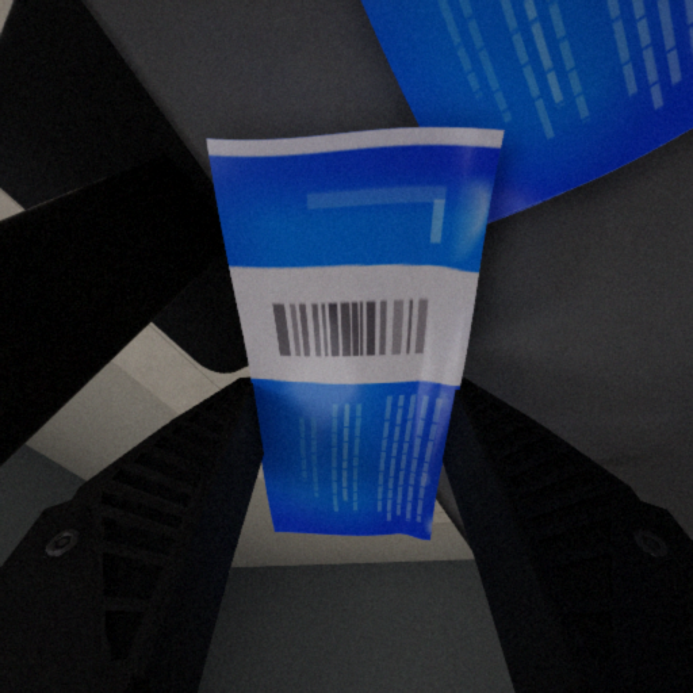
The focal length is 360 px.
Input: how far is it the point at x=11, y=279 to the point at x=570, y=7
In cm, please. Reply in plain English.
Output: The real-world distance between the point at x=11, y=279 and the point at x=570, y=7 is approximately 40.9 centimetres.
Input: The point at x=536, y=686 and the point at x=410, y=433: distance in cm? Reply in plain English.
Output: Measured point to point, the point at x=536, y=686 and the point at x=410, y=433 are 5.9 centimetres apart.
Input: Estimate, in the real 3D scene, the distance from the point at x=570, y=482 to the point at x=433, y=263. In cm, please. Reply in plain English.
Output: The actual distance between the point at x=570, y=482 and the point at x=433, y=263 is close to 5.3 centimetres.
